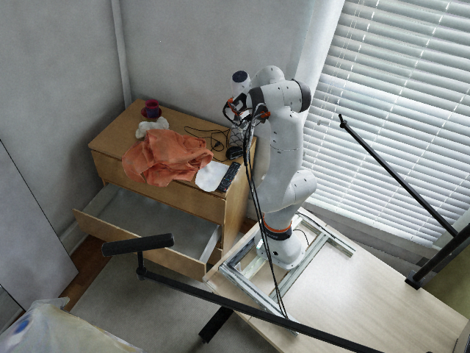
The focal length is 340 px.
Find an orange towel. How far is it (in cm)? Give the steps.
Position in the image: (172, 151)
Edge pixels: (127, 150), (204, 167)
Span in pixels = √((204 - 127)² + (167 - 150)²) = 79 px
True span ≈ 40.3 cm
Distance = focal length × true span / span in pixels = 340 × 40.3 / 79 = 173.4 cm
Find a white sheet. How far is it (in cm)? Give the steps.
Position in the image: (211, 180)
Edge pixels: (201, 169), (221, 180)
Span in pixels = √((221 - 201)² + (180 - 169)²) = 23 px
True span ≈ 12.3 cm
Distance = focal length × true span / span in pixels = 340 × 12.3 / 23 = 181.8 cm
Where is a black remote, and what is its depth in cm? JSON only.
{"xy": [233, 172], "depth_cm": 173.7}
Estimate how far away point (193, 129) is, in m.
1.915
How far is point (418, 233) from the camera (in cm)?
191.4
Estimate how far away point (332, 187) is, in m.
1.921
